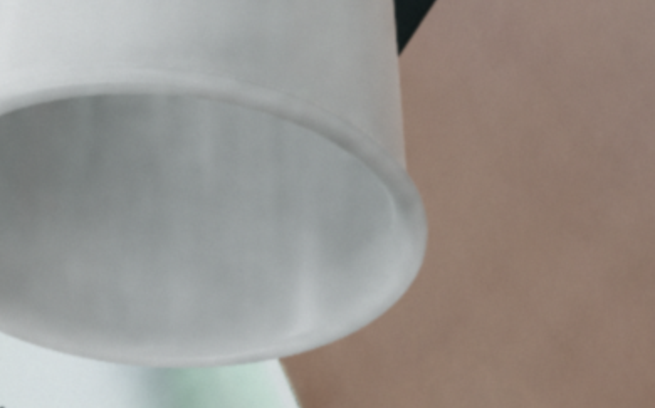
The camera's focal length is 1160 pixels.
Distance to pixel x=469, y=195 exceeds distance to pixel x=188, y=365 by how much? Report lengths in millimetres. Approximately 490 millimeters.
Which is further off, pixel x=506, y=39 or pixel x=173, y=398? Pixel x=173, y=398.
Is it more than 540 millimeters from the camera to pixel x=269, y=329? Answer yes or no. No.
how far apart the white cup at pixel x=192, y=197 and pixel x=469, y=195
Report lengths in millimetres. Approximately 486 millimeters.
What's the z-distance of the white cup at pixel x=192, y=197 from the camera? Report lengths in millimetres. Approximately 274 millimeters.
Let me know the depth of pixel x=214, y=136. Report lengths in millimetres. Approximately 283 millimeters.
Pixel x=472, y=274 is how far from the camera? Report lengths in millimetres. Approximately 735 millimeters.
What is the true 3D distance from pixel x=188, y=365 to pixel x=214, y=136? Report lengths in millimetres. Approximately 59 millimeters.
